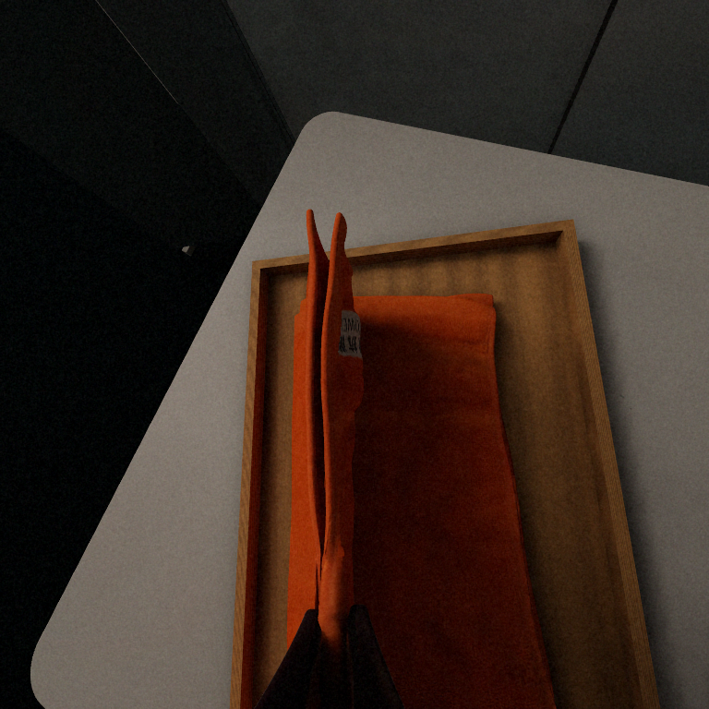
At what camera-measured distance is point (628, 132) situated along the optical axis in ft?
1.263

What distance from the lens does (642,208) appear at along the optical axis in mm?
275

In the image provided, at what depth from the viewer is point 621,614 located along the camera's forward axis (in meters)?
0.211

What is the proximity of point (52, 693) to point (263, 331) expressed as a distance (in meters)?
0.351

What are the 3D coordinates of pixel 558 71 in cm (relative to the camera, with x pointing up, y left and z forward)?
(28.3, -20.5, 35.1)

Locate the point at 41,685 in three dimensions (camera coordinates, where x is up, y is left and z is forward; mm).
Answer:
(-281, 266, 297)

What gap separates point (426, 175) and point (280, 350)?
0.208 metres

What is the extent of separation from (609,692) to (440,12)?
0.547 m

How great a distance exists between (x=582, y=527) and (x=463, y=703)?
5.14 inches

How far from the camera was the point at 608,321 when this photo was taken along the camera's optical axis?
0.862ft

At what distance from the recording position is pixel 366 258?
295 millimetres

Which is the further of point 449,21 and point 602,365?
point 449,21

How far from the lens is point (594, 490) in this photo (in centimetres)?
23.5

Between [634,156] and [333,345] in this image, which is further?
[634,156]

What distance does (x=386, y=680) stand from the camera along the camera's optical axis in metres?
0.082

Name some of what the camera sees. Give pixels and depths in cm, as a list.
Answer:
- wooden tray wall (617, 548): 21.2 cm

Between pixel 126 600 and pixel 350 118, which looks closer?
pixel 126 600

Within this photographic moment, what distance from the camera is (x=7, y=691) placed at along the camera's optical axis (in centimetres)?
108.9
